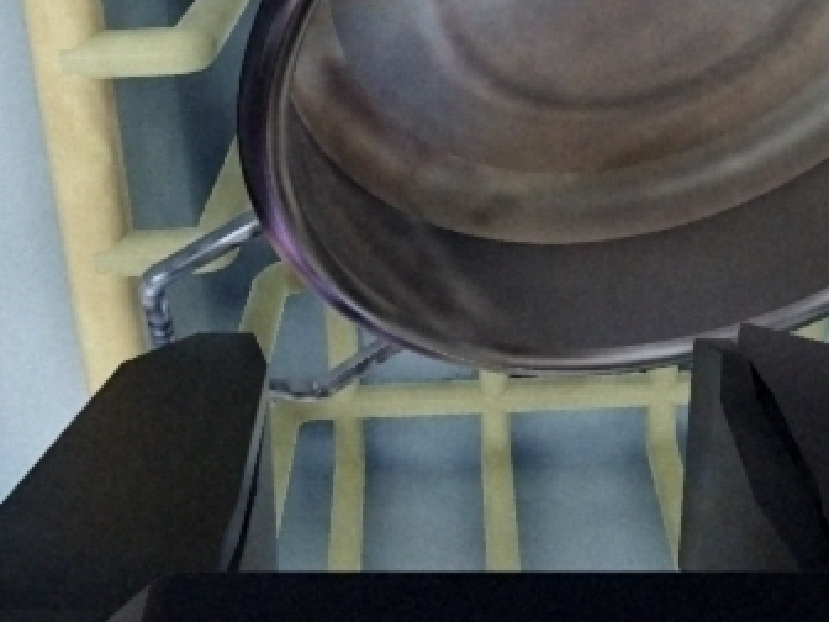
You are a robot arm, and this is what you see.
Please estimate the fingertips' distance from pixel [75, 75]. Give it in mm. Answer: About 72 mm.
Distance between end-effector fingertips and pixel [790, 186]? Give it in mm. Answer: About 101 mm.
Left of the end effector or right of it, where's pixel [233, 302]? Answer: Left.
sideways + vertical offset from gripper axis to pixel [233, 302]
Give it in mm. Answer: Left by 34 mm; down by 43 mm.
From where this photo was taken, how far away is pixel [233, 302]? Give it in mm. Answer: About 226 mm.
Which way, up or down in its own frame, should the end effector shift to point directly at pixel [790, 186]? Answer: Down.
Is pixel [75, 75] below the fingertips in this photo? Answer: No.
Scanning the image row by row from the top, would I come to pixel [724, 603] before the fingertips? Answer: No.
